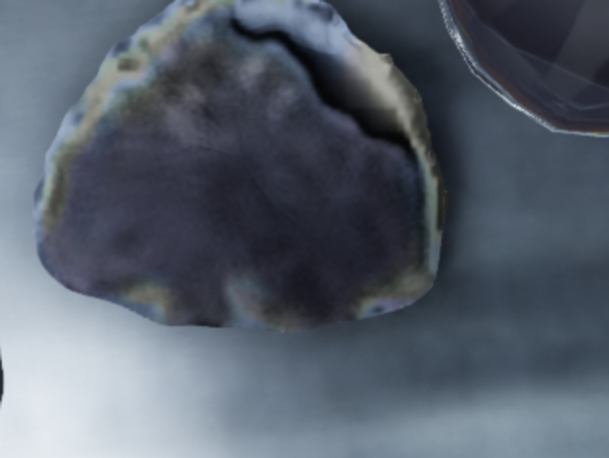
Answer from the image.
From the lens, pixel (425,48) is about 18.8 cm away.
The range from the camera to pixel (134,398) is 18.3 cm.
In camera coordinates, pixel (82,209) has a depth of 15.7 cm.
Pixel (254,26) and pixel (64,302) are 7.1 cm apart.
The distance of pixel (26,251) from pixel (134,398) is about 3.8 cm.
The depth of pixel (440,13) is 18.8 cm.
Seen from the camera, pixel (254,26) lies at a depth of 16.6 cm.
